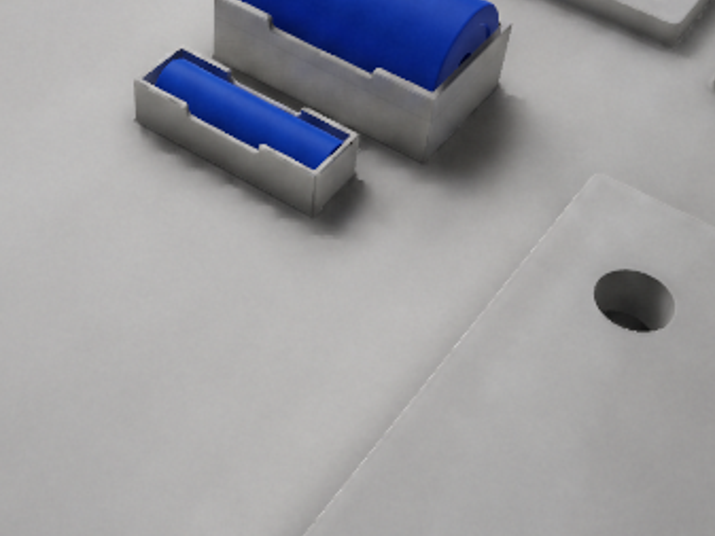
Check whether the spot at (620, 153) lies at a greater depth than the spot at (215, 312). yep
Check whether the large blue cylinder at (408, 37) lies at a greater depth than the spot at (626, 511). yep
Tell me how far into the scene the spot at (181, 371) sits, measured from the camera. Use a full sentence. Seen from the camera, the spot at (181, 371) lies at a depth of 244 millimetres.
